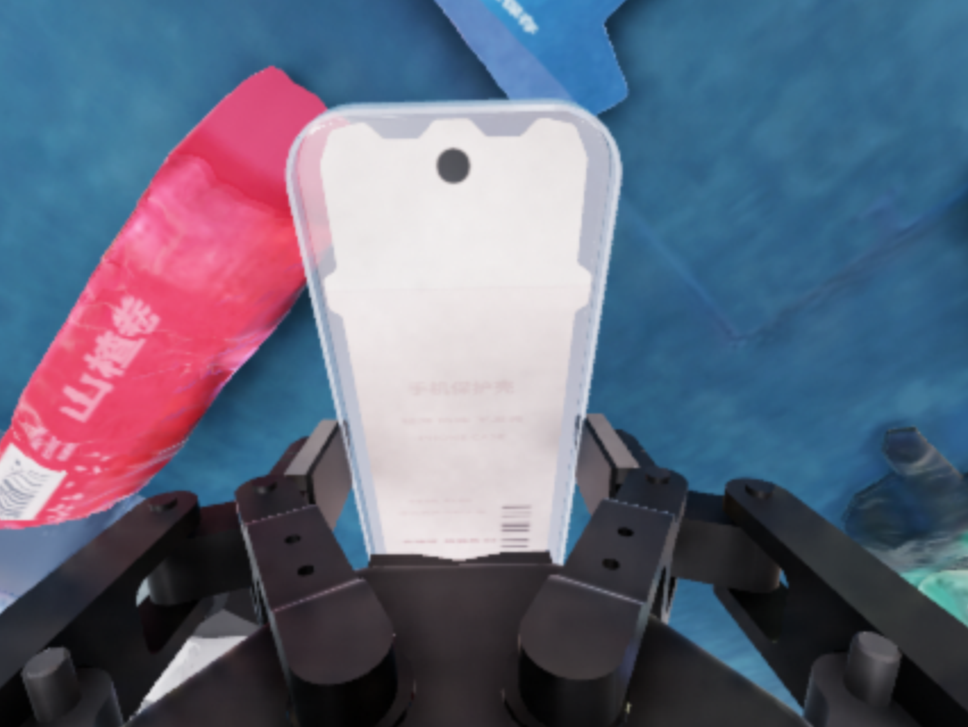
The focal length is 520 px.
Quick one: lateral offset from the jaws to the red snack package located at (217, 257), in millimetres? The side-to-side move that centers the gripper on the red snack package located at (217, 257) is 70 mm left.
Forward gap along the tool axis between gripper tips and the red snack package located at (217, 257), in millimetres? Counting only the direction the gripper points, the red snack package located at (217, 257) is ahead of the jaw tips by 9 mm.
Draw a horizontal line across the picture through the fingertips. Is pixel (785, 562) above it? No.
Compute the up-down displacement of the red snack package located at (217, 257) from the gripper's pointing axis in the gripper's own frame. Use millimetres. Looking through the wrist camera, the vertical separation between the gripper's forward line and the red snack package located at (217, 257) is 55 mm up.
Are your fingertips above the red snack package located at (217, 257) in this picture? No.
